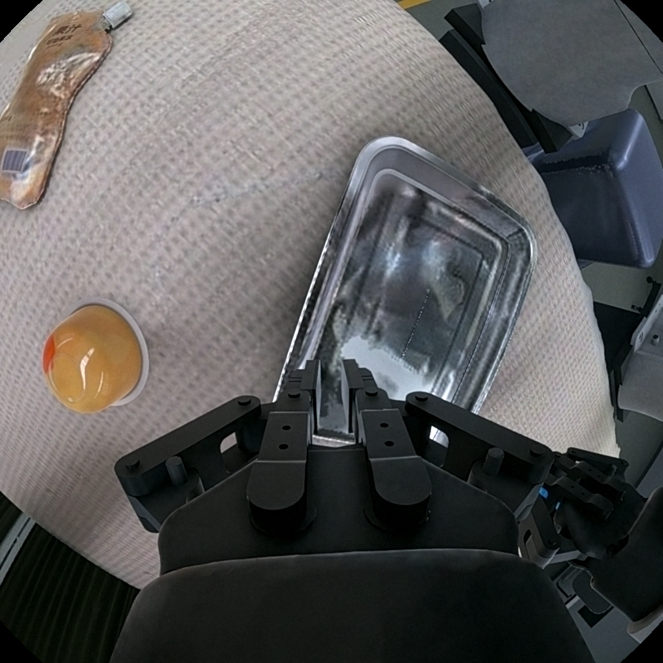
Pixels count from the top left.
Does the golden brown pouch located at x=24, y=185 or the spot at pixel x=522, y=338 sit farther from the camera?
The spot at pixel x=522, y=338 is the farther one.
camera to the jelly cup located at x=94, y=353 distance pls
No need to be exact.
15 cm.
From the camera, how far is the spot at pixel x=175, y=221? No need to be exact.
Estimated at 18 cm.
Looking at this photo, what's the depth of the spot at pixel x=536, y=438? No need to be exact.
Around 31 cm.
